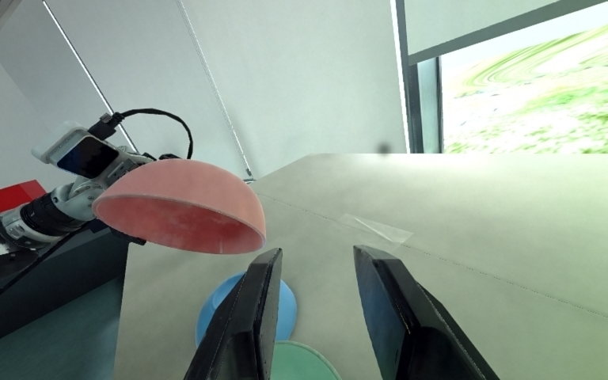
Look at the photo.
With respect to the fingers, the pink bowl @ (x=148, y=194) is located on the left.
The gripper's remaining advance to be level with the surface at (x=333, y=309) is 5 inches.
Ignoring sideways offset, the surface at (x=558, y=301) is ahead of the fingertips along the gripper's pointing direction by 3 inches.
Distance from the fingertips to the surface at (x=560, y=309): 11 inches.
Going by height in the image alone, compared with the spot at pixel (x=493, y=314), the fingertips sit higher.
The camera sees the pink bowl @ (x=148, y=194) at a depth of 5 inches.
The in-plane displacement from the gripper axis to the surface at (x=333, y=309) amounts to 1 inch right and 6 inches down.
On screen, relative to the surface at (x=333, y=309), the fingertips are higher.
